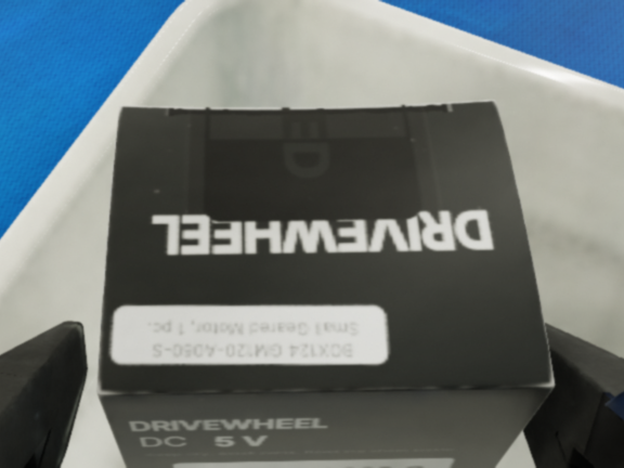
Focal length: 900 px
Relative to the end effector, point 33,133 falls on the left.
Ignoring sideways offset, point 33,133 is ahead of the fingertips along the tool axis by thirteen centimetres.
